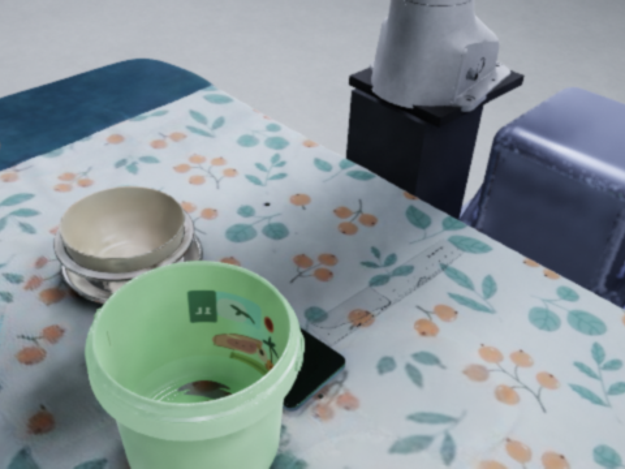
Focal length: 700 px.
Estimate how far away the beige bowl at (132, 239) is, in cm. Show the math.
Physical size ≈ 11.6 cm
Edges: (58, 229), (183, 229)
Size in the image = 183 - 58 = 125 px
Distance = focal length × physical size / size in the image = 700 × 11.6 / 125 = 65.0 cm
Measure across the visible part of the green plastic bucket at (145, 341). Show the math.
Physical size ≈ 14.0 cm
Edges: (87, 364), (302, 364)
Size in the image = 302 - 87 = 215 px
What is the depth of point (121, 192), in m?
0.706
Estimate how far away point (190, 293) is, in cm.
54.1
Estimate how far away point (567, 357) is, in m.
0.619
